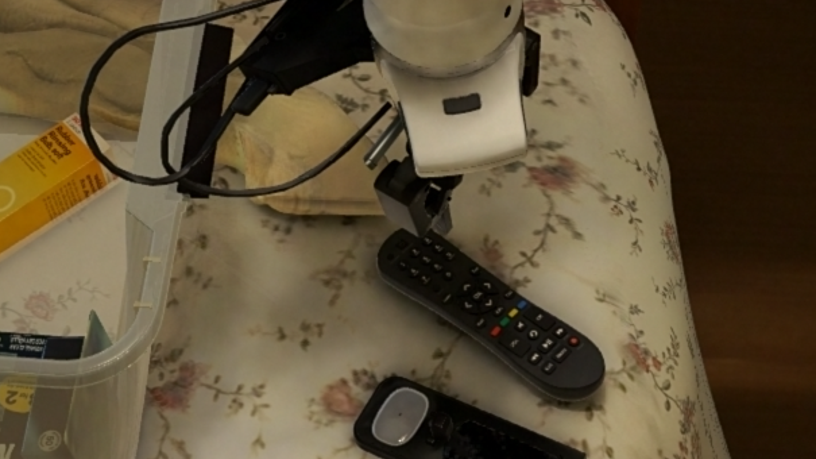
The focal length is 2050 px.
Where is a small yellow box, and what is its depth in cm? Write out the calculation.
Pixel: (49, 188)
Opposite edges: (4, 159), (46, 223)
Size in the image = √((46 − 4)² + (223 − 159)²) = 77 px
True size ≈ 5.6 cm
Distance = focal length × true size ÷ size in the image = 2050 × 5.6 ÷ 77 = 149.1 cm
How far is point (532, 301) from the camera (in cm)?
143.7
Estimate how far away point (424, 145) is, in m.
1.120
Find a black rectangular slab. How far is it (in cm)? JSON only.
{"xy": [492, 448], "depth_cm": 135.2}
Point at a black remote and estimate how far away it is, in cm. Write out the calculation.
Pixel: (494, 303)
Opposite edges: (475, 338), (510, 287)
Size in the image = √((510 − 475)² + (338 − 287)²) = 62 px
True size ≈ 4.4 cm
Distance = focal length × true size ÷ size in the image = 2050 × 4.4 ÷ 62 = 145.5 cm
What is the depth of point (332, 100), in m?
1.492
